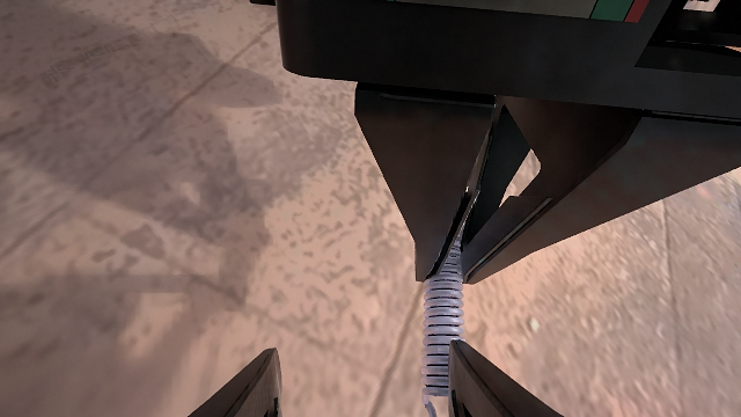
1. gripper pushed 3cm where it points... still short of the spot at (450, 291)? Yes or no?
No.
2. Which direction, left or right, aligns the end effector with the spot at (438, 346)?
Right, no doubt.
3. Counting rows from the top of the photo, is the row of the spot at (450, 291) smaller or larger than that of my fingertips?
The row number is smaller for the spot at (450, 291).
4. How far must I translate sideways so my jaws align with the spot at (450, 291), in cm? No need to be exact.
Around 3cm to the right.
